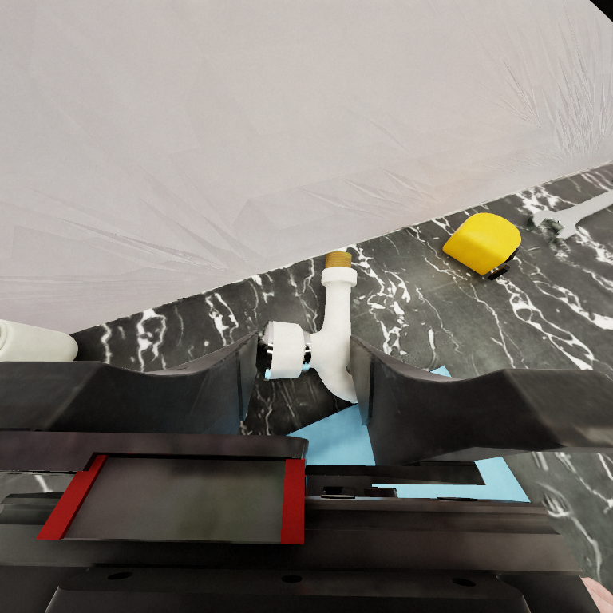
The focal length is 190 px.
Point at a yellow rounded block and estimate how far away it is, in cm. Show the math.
Position in the image: (492, 250)
Endpoints: (461, 225), (509, 260)
Size in the image = sqrt((509 - 461)**2 + (260 - 225)**2) = 59 px
Actual size ~ 6.0 cm
Depth = focal length * actual size / size in the image = 190 * 6.0 / 59 = 19.3 cm
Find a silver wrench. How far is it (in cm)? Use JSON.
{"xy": [570, 215], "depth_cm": 23.5}
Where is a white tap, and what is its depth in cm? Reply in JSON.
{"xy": [305, 350], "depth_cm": 12.6}
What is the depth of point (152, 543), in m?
0.026
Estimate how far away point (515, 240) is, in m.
0.188
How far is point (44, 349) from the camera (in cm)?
13.6
